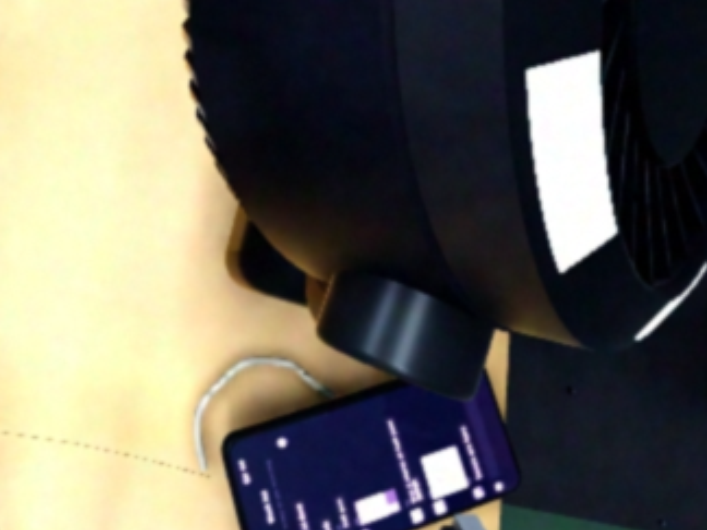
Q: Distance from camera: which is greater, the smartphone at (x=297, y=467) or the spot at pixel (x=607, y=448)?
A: the spot at pixel (x=607, y=448)
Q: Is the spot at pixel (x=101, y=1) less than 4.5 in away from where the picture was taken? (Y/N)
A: N
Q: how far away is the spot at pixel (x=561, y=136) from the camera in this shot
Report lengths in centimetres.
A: 8.7 cm
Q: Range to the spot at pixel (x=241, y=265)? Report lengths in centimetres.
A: 26.0 cm
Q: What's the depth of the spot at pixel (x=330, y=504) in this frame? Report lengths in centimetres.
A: 29.9 cm
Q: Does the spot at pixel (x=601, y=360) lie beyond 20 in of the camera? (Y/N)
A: Y
